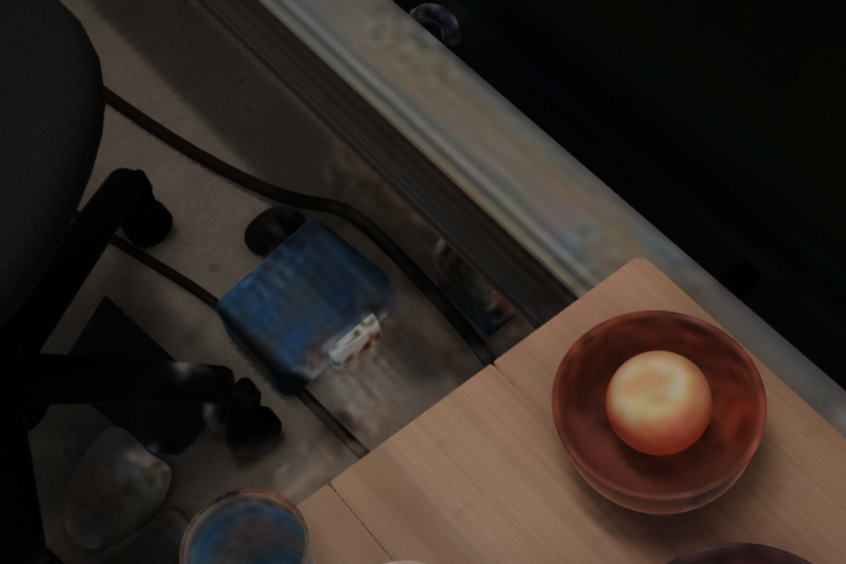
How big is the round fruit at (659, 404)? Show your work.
Real size ~ 7.1 cm
Edge pixels: (659, 350), (659, 455)
Size in pixels = 455 - 350 = 105 px
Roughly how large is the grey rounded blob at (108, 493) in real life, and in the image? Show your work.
Real size ~ 12.6 cm
Edge pixels: (71, 539), (146, 449)
Size in pixels = sqrt((146 - 71)**2 + (539 - 449)**2) = 117 px
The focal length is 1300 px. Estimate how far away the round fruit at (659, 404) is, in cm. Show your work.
Depth = focal length * real size / size in pixels = 1300 * 7.1 / 105 = 87.9 cm
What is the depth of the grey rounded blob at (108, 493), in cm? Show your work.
Depth = focal length * real size / size in pixels = 1300 * 12.6 / 117 = 140.0 cm
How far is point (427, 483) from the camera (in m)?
0.927
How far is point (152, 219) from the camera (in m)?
1.591
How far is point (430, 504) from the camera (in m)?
0.918
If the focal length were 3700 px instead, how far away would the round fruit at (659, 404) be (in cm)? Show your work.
Depth = focal length * real size / size in pixels = 3700 * 7.1 / 105 = 250.2 cm
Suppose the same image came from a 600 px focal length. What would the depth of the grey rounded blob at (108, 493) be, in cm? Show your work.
Depth = focal length * real size / size in pixels = 600 * 12.6 / 117 = 64.6 cm
